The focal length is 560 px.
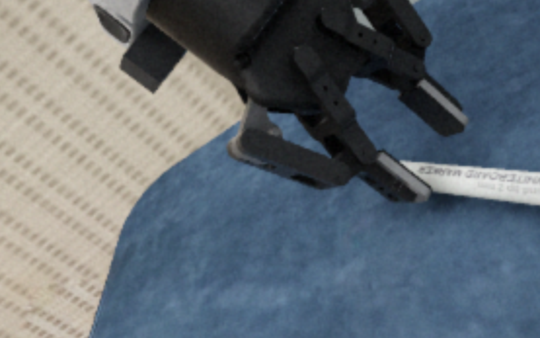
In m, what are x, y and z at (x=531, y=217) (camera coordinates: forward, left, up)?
(0.277, -0.131, -0.024)

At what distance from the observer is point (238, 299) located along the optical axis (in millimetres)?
390

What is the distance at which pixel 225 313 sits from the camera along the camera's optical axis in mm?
390

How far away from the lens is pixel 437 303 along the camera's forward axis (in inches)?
11.11

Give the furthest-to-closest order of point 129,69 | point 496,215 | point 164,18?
point 129,69 → point 496,215 → point 164,18

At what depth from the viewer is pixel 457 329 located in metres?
0.27

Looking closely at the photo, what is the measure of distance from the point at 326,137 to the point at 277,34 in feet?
0.20

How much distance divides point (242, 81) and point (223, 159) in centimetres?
27.1

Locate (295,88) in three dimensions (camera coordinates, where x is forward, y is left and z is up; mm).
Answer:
(277, -13, 39)

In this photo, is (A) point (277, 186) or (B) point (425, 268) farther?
(A) point (277, 186)

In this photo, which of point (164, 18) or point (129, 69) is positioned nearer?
point (164, 18)

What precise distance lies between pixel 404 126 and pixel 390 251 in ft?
0.34

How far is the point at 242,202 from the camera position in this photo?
0.47 meters

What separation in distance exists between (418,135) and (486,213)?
9.1cm

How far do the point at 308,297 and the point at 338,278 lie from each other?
22 millimetres

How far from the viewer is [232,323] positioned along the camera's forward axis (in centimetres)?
37.8

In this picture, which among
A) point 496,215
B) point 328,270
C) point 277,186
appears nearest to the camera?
point 496,215

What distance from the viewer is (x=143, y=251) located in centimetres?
52.8

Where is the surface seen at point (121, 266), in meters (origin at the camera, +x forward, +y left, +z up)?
(0.537, 0.138, -0.091)

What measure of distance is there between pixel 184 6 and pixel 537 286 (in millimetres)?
204

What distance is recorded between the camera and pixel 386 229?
33.8cm

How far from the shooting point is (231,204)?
0.48 meters
